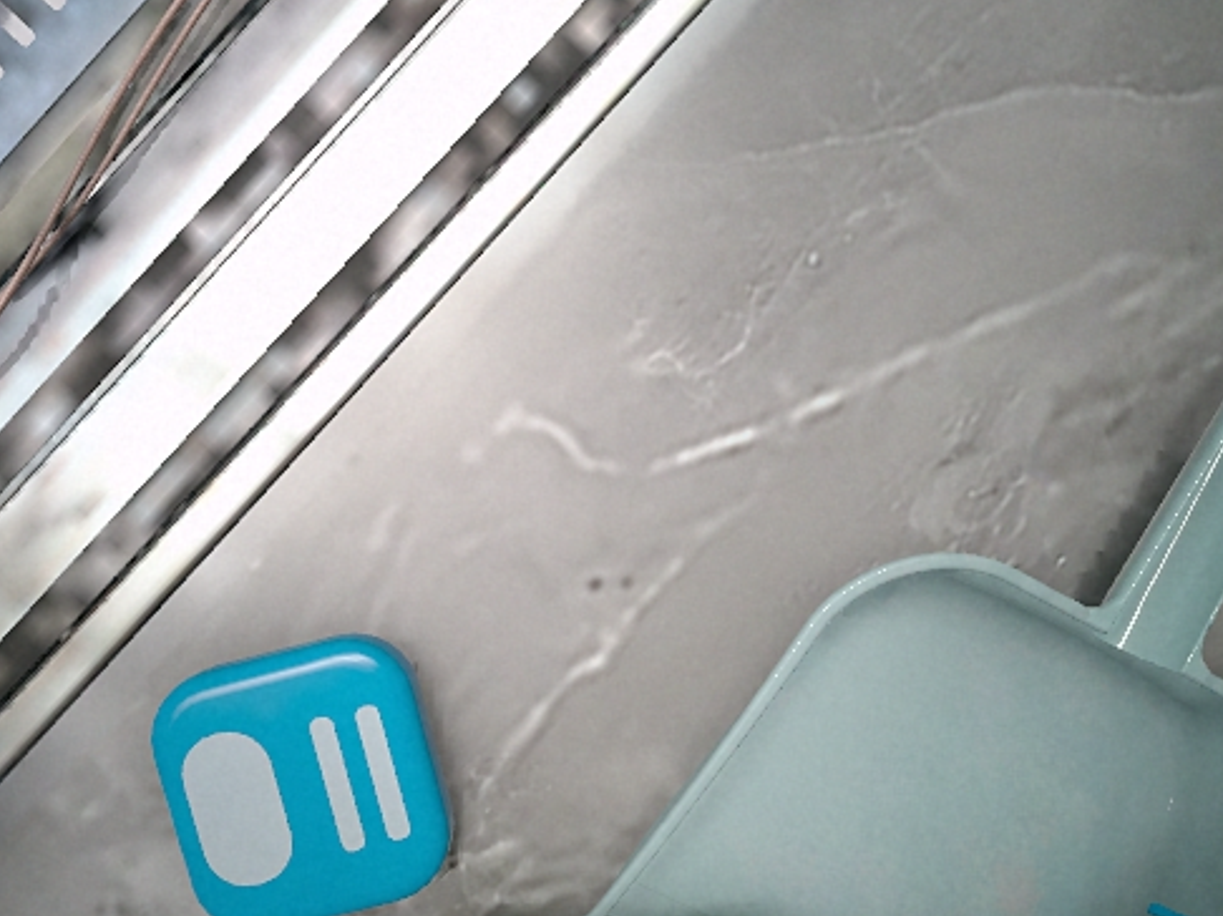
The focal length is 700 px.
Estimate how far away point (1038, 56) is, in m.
0.16
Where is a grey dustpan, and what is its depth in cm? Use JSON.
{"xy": [849, 816], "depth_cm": 16.5}
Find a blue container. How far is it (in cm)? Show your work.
Location: (303, 738)
Opposite edges: (171, 817), (437, 750)
Apparent size = √((437 - 171)² + (817 - 750)²) = 274 px
Real size ≈ 5.8 cm
Depth = focal length · real size / apparent size = 700 · 5.8 / 274 = 14.8 cm
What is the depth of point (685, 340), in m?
0.16
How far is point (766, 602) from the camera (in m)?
0.16
